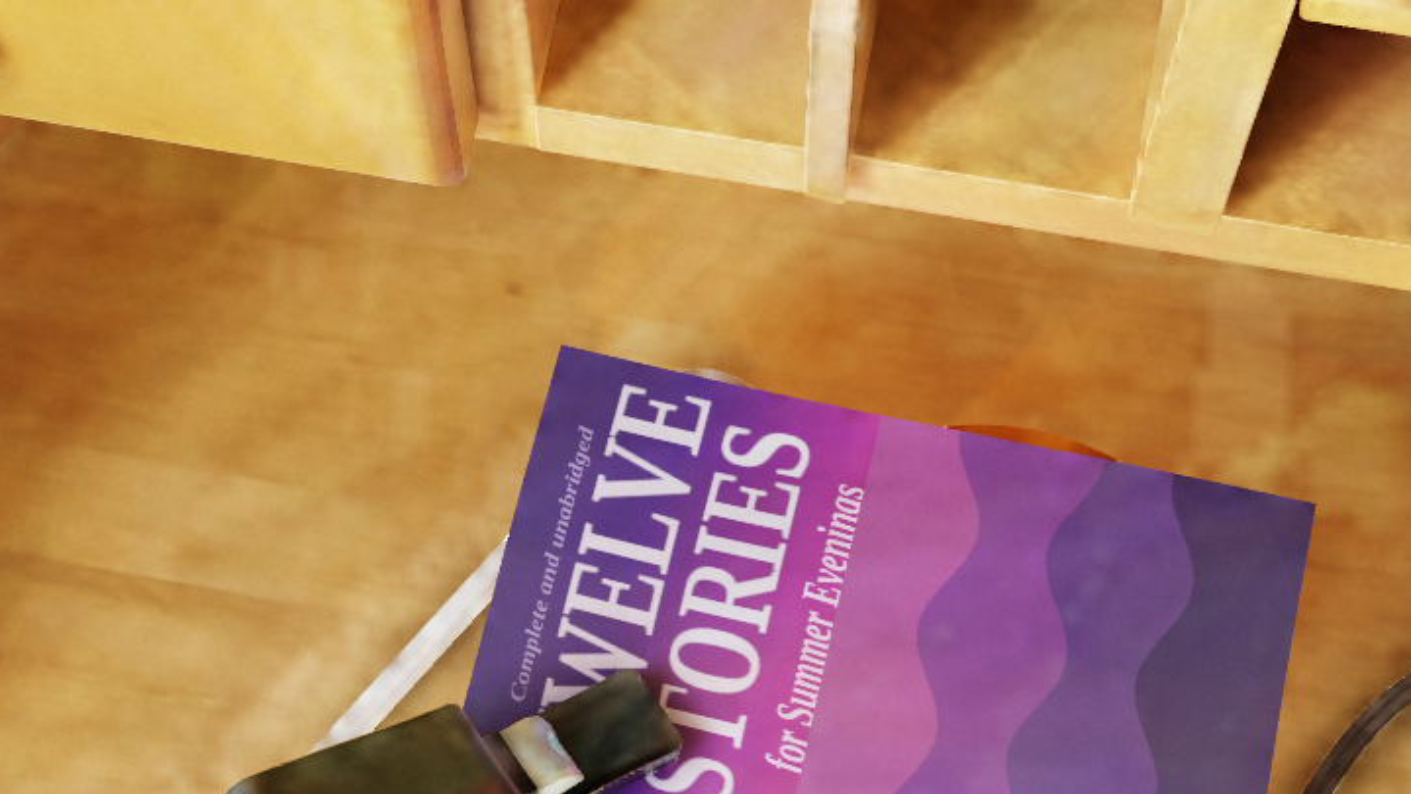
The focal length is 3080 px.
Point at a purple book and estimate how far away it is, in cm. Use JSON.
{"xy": [841, 587], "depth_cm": 66.4}
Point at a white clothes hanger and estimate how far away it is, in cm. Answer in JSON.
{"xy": [416, 655], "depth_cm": 74.1}
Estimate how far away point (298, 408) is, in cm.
77.5
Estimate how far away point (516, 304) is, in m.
0.783
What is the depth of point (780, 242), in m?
0.786
